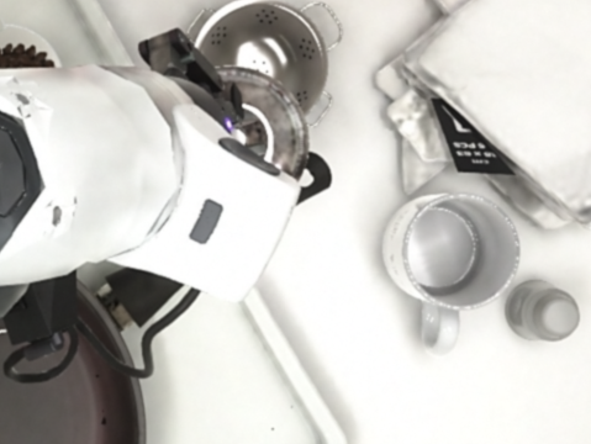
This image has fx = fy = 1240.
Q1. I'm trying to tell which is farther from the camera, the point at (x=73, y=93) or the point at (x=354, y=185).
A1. The point at (x=354, y=185)

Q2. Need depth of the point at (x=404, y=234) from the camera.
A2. 87.7 centimetres

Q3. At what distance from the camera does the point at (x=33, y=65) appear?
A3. 91.3 centimetres

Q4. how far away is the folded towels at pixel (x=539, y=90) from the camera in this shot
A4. 90.7 centimetres

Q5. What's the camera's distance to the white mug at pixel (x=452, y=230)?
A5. 96.9 centimetres

